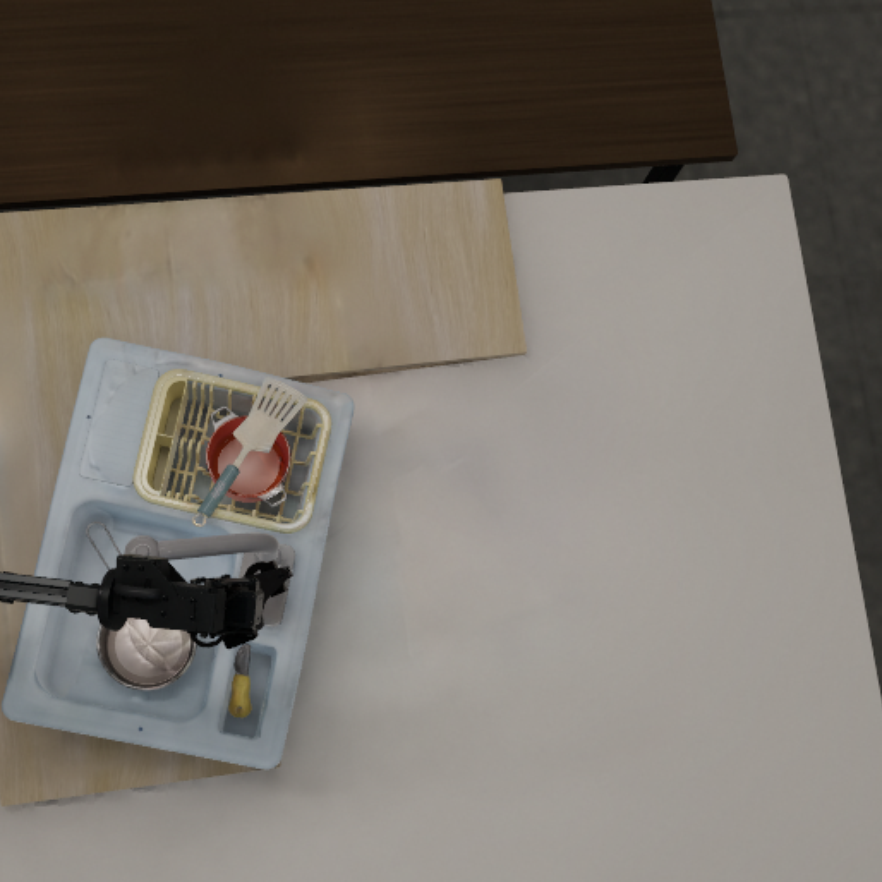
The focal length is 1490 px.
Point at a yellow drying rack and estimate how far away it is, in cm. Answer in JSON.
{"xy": [155, 445], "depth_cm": 151.4}
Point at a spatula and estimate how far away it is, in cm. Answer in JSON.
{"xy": [261, 422], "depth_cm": 152.9}
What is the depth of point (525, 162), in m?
1.76
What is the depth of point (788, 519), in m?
1.72
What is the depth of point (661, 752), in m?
1.65
